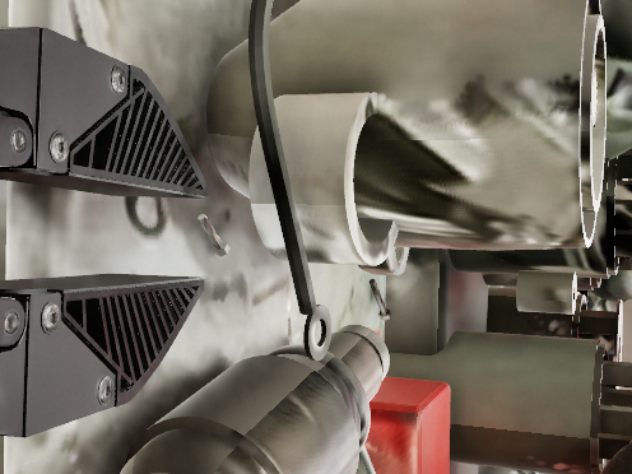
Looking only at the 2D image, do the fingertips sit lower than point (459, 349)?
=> No.
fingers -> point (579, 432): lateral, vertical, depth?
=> Right by 12.5 cm, down by 9.7 cm and forward by 21.5 cm.
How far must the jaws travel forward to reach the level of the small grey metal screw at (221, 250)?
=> ~6.4 cm.
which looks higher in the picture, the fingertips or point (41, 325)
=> The fingertips.
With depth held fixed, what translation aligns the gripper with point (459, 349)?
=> Right by 6.2 cm and down by 6.0 cm.
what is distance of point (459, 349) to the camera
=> ~43.1 cm.
